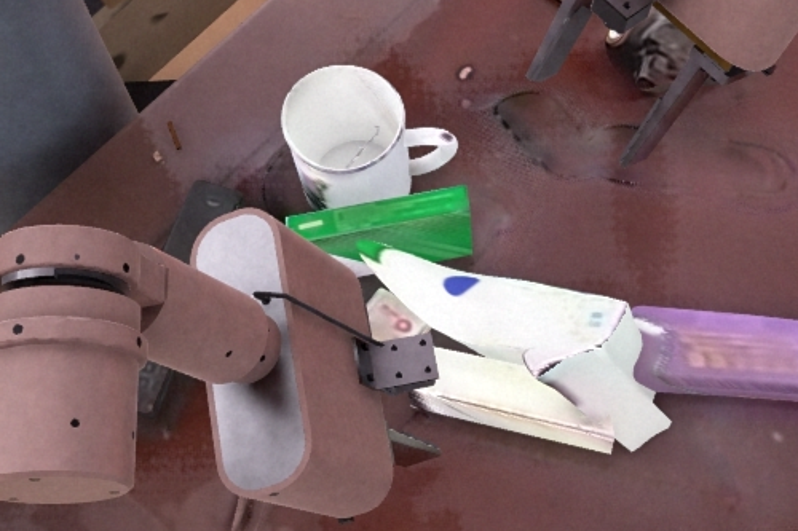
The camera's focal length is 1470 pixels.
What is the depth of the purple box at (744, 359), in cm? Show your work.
Real size ≈ 5.8 cm
Edge pixels: (741, 396), (748, 314)
Size in pixels = √((748 - 741)² + (396 - 314)²) = 82 px
Depth = focal length · real size / size in pixels = 1470 · 5.8 / 82 = 104.0 cm
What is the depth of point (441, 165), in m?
1.055
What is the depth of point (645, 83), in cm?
111.0
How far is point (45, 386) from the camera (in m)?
0.562
